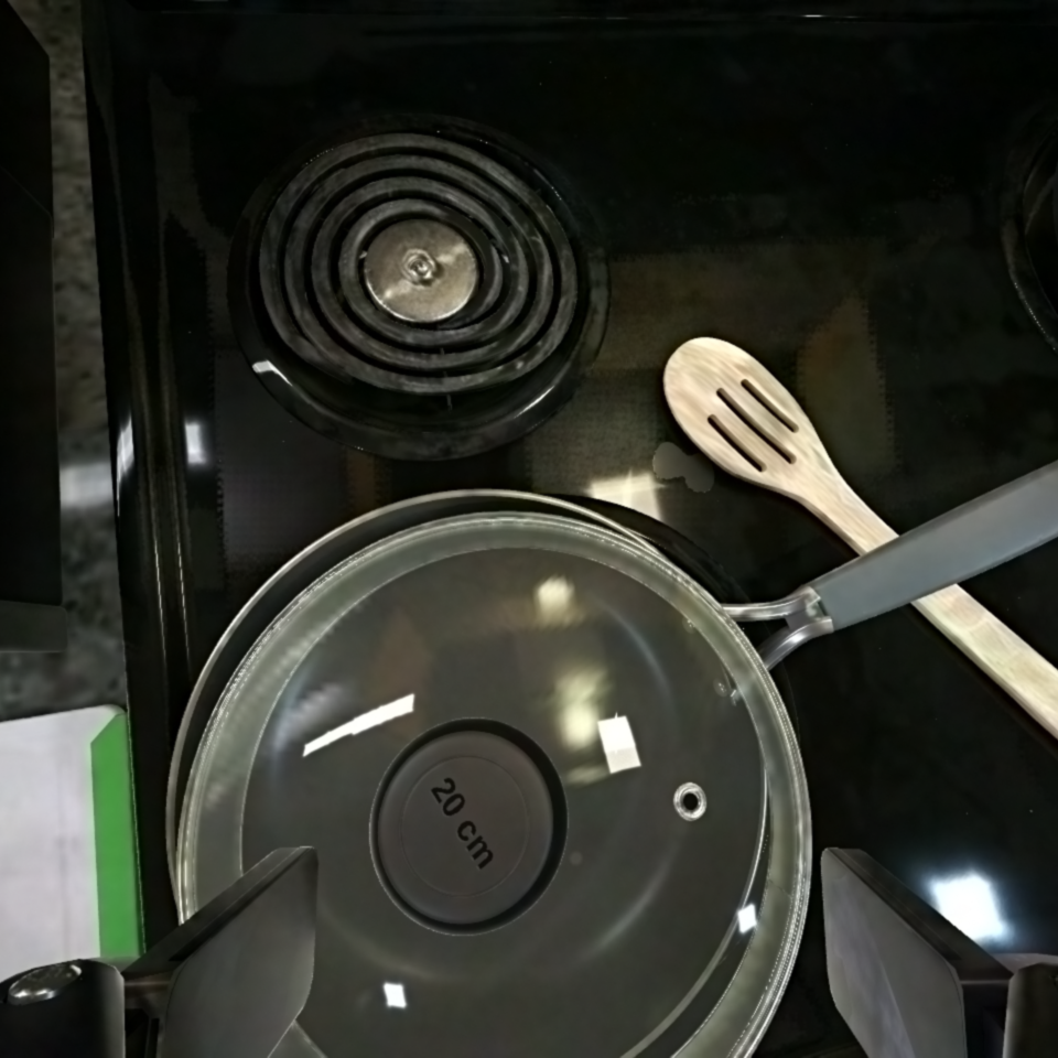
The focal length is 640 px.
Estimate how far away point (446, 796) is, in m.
0.161
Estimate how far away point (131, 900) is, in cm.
29.3
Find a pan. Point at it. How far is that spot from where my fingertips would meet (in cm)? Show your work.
Where the fingertips would meet: at (573, 888), depth: about 10.7 cm
Pan: at (855, 591), depth: about 23.4 cm
Forward = object depth - fingertip depth = 23.4 - 10.7 = 12.7 cm
Right of the fingertips: about 10.3 cm
Down from the fingertips: about -3.8 cm
Straight-line distance = sqrt(forward^2 + right^2 + down^2) = sqrt(12.7^2 + 10.3^2 + (-3.8)^2) = 16.8 cm
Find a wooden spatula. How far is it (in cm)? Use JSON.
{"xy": [809, 483], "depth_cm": 31.3}
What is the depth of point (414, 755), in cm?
16.5
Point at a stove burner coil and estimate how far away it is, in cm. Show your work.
Position in the image: (413, 283)
Opposite edges: (261, 244), (577, 284)
Span in the image = sqrt((577 - 261)^2 + (284 - 244)^2) = 319 px
True span: about 14.8 cm
Depth = focal length * true span / span in the image = 640 * 14.8 / 319 = 29.7 cm
